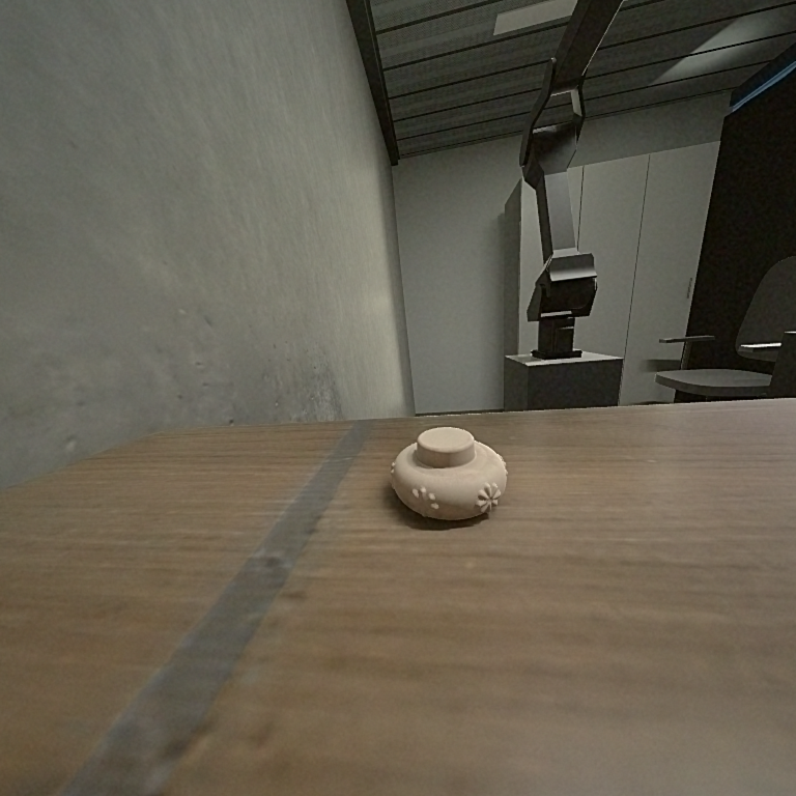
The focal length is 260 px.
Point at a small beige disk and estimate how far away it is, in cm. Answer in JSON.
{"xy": [436, 471], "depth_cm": 10.6}
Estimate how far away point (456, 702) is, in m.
0.053
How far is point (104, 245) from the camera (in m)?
0.240
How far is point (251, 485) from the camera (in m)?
0.144
